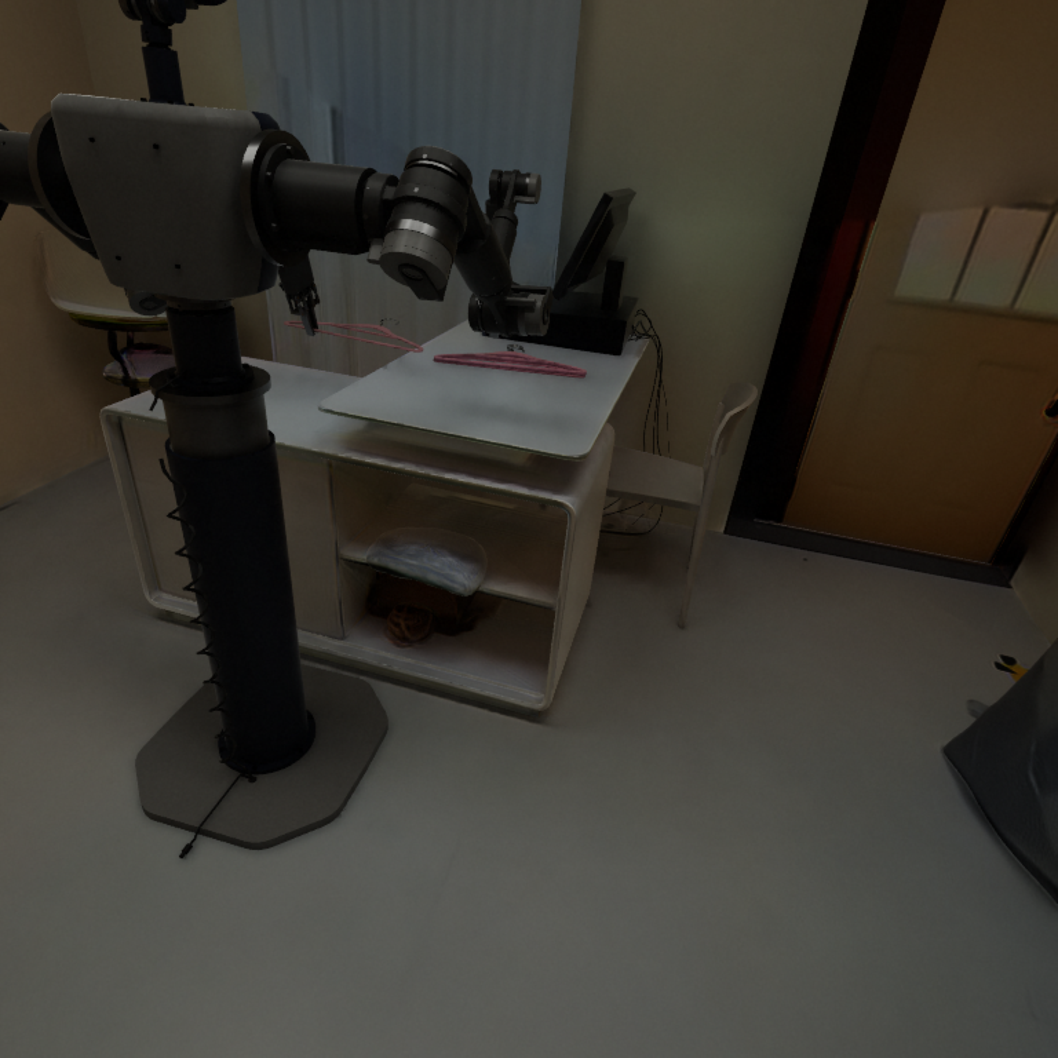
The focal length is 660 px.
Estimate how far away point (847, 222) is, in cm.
217.0
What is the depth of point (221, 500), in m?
1.14
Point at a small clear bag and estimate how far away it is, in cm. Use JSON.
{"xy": [433, 558], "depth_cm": 154.9}
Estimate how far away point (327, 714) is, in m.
1.62
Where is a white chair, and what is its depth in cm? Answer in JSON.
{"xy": [674, 478], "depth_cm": 205.4}
